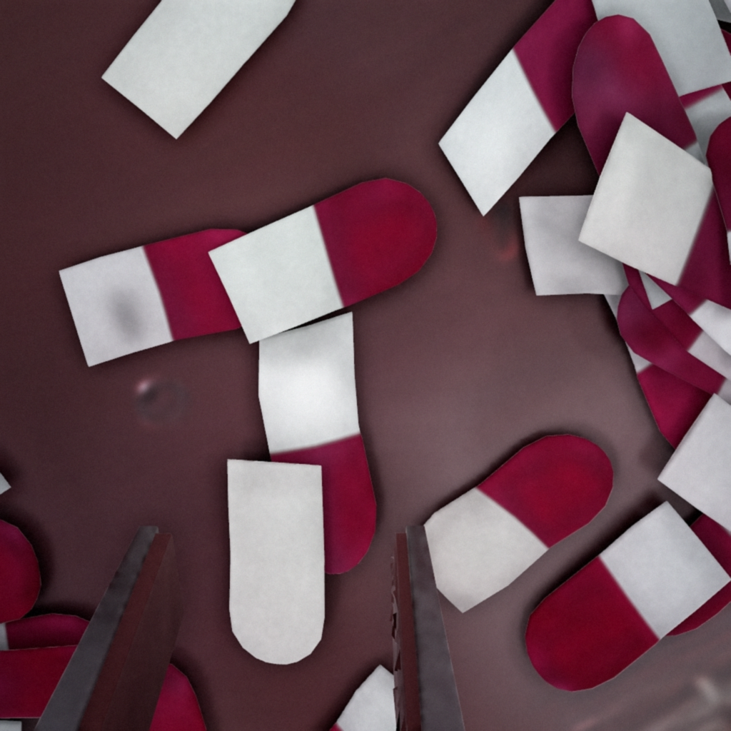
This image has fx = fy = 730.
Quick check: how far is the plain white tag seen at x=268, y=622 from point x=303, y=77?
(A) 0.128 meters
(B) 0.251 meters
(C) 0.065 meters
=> A
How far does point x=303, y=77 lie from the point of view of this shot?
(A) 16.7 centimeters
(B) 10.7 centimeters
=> A
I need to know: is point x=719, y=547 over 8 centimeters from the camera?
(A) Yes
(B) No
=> A
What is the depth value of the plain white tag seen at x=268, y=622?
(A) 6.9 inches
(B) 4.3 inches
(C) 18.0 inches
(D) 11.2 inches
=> A
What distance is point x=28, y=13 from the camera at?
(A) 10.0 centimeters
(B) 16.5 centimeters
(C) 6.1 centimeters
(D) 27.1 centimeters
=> B
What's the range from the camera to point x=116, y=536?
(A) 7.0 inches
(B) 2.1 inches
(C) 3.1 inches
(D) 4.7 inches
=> A
